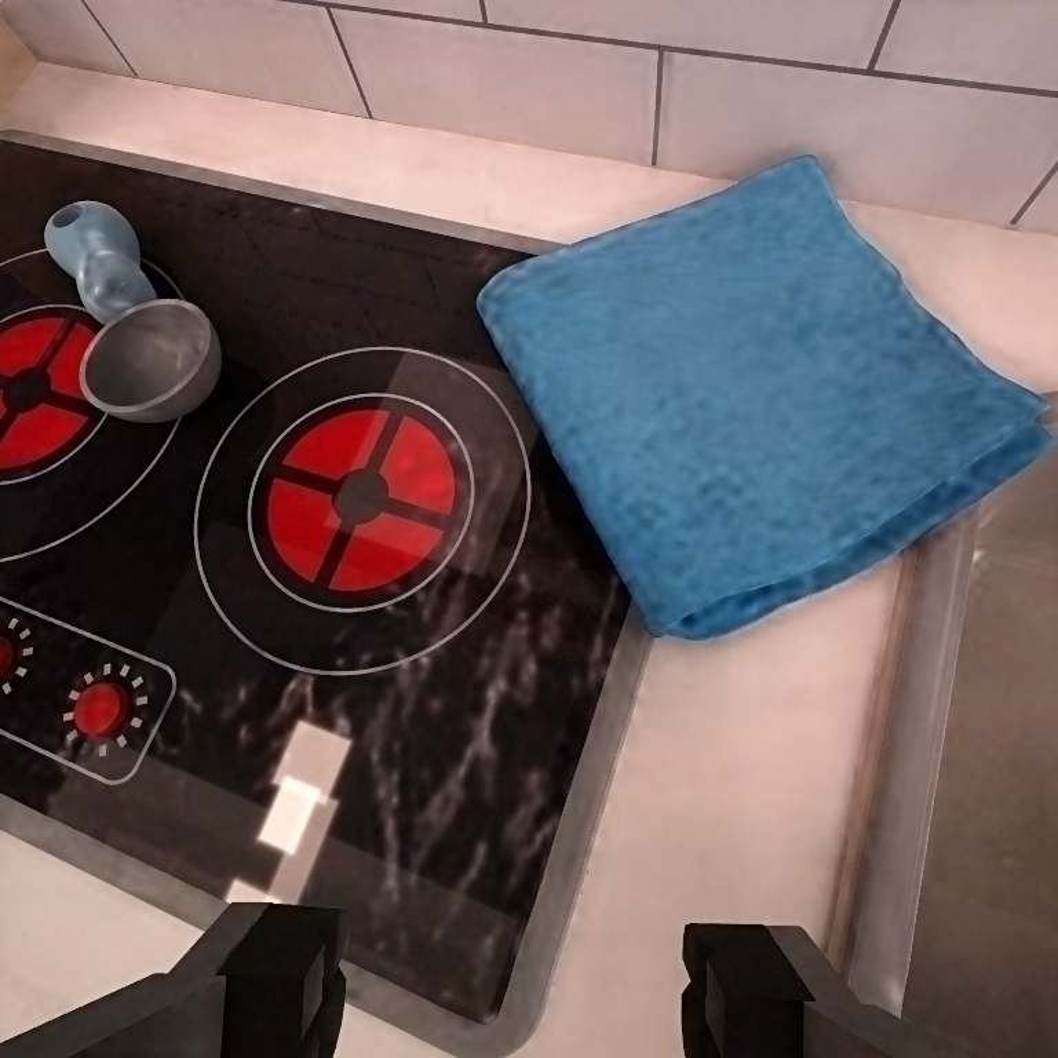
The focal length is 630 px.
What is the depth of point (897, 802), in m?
0.129
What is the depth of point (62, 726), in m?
0.154
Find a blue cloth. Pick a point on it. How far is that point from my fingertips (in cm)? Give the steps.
Where the fingertips would meet: at (514, 962), depth ≈ 8.4 cm
Blue cloth: at (762, 340), depth ≈ 15.8 cm
Forward = object depth − fingertip depth = 15.8 − 8.4 = 7.4 cm
Right of the fingertips ≈ 6.0 cm
Down from the fingertips ≈ -10.5 cm
Straight-line distance = √(forward² + right² + down²) = √(7.4² + 6.0² + (-10.5)²) = 14.2 cm
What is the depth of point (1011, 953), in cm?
17.4
